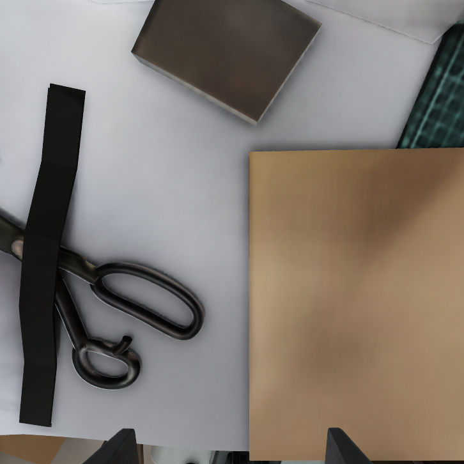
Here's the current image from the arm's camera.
How far past the fingertips, in the pointing direction, is point 463,335?
roughly 17 cm

How far is the fingertip position from point 365,312?
roughly 20 cm

My fingers vs point 188,2: how far apart, left to right?
3 cm left

What distance along the pointing axis separates the jaws from the dark brown block at 250,75?
roughly 17 cm

